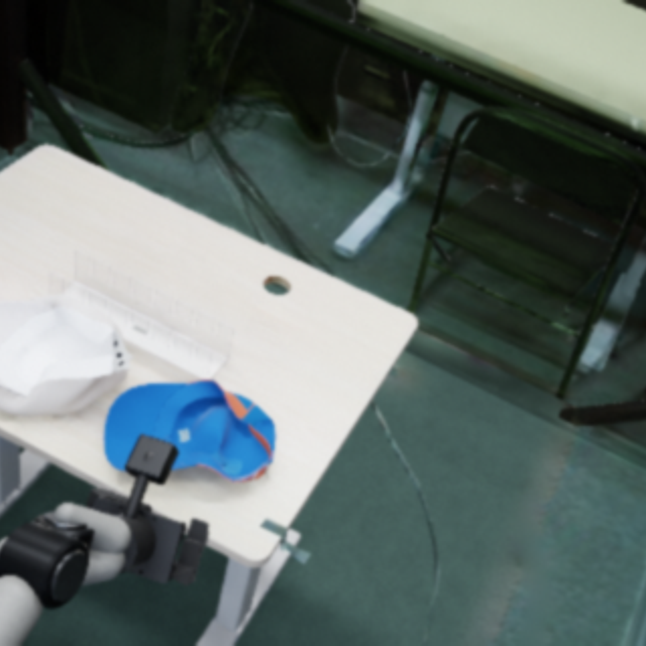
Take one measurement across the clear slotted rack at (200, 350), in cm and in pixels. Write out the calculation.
True size ≈ 30.2 cm
Edge pixels: (52, 270), (227, 358)
Size in pixels = √((227 - 52)² + (358 - 270)²) = 196 px
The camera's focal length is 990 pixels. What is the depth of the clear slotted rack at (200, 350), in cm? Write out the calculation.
Distance from the camera = focal length · true size / size in pixels = 990 · 30.2 / 196 = 152.5 cm
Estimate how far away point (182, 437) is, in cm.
144.8
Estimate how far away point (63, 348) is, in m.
1.521
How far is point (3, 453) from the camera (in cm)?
198.2
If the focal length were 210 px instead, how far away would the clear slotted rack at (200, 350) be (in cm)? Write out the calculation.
Distance from the camera = focal length · true size / size in pixels = 210 · 30.2 / 196 = 32.4 cm
